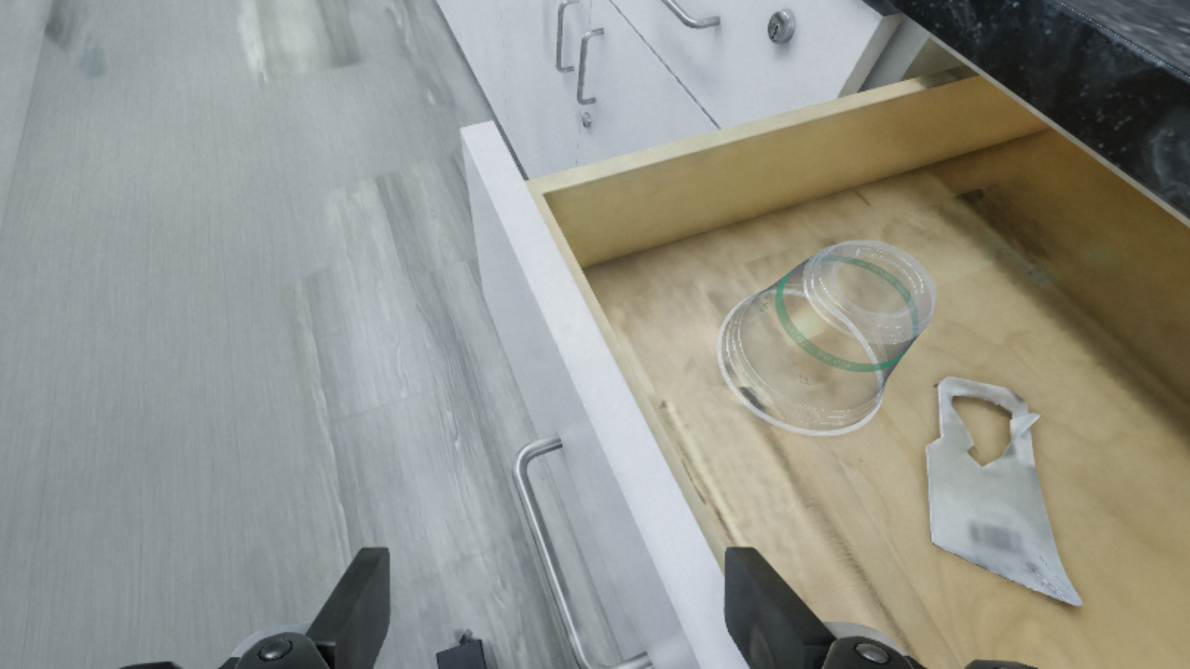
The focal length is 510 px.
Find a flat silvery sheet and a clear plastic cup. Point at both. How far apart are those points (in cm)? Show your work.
Flat silvery sheet: pixel (981, 525), depth ≈ 25.8 cm
Clear plastic cup: pixel (774, 338), depth ≈ 27.4 cm
Offset across the image ≈ 13.5 cm
Depth offset = 27.4 - 25.8 = 1.6 cm
Straight-line distance = sqrt(offset across the image^2 + depth offset^2) = sqrt(13.5^2 + 1.6^2) = 13.6 cm
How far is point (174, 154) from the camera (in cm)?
145.9
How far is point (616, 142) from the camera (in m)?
0.731
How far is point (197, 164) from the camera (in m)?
1.437
